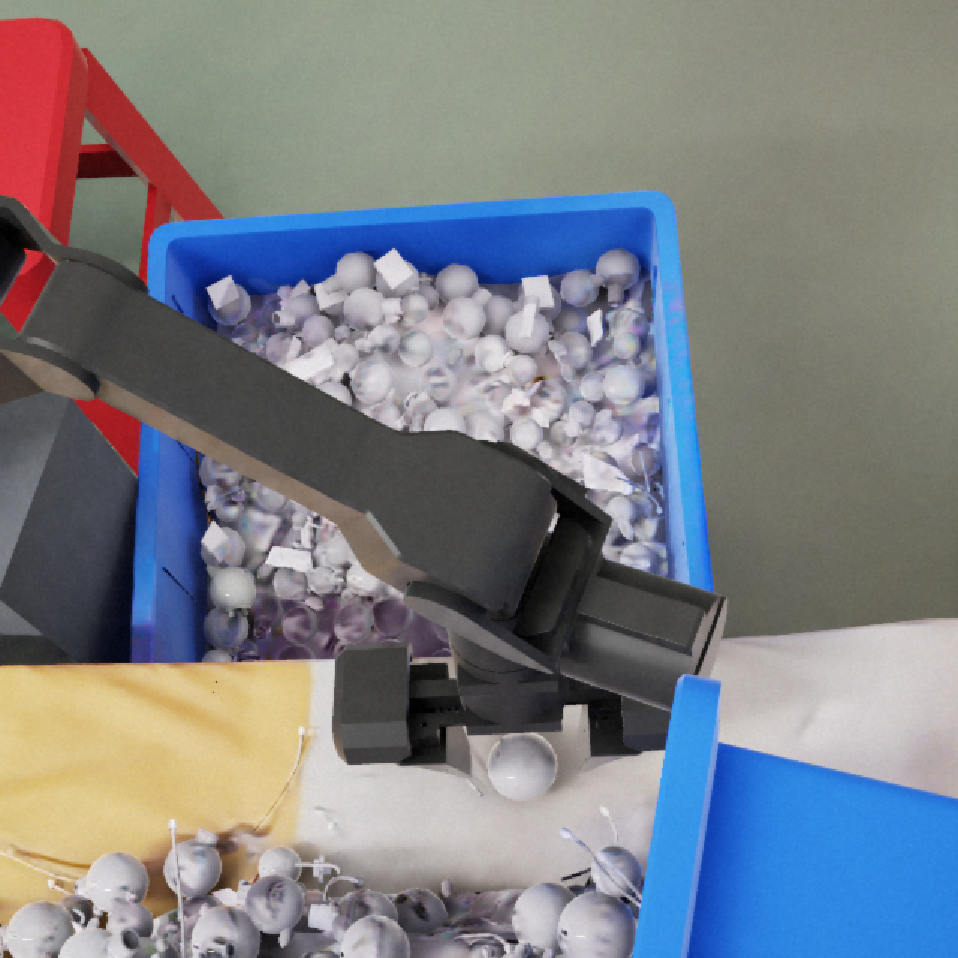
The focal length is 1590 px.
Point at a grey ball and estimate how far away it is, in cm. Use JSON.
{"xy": [533, 765], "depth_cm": 87.2}
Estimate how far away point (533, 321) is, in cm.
122.3
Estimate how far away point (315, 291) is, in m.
1.302
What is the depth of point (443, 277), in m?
1.268
